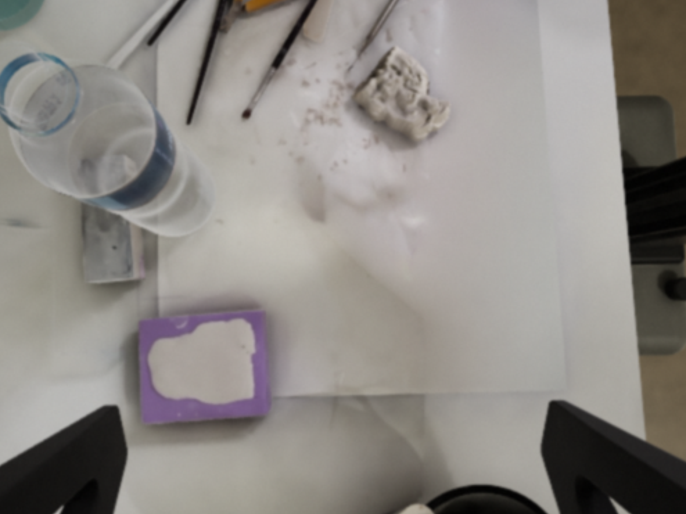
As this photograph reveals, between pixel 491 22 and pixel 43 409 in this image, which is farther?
pixel 491 22

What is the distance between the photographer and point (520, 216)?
413 mm

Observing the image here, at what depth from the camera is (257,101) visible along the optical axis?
0.408m

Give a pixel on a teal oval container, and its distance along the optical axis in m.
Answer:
[20, 9], 0.392 m

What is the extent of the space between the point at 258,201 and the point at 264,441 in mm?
180

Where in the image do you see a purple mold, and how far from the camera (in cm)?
(154, 408), 37.3 cm

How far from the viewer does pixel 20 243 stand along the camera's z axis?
0.398 meters

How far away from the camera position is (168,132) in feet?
0.872

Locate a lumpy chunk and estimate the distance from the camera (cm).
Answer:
(395, 99), 39.8 cm

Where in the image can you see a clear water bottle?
(117, 140)

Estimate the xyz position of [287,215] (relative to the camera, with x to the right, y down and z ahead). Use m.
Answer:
(-0.043, -0.032, 0.407)

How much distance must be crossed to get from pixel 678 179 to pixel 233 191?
0.608 metres

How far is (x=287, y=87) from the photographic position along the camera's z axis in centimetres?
41.4

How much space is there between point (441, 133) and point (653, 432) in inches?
40.61

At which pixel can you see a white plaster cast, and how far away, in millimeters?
(183, 374), 376 millimeters

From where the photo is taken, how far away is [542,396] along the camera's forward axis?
0.406m

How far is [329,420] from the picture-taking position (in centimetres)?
39.9

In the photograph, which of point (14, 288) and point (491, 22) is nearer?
point (14, 288)

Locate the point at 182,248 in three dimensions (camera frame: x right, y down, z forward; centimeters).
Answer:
(-12.3, -0.6, 40.2)

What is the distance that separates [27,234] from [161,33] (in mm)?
189

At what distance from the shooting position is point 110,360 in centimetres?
39.5
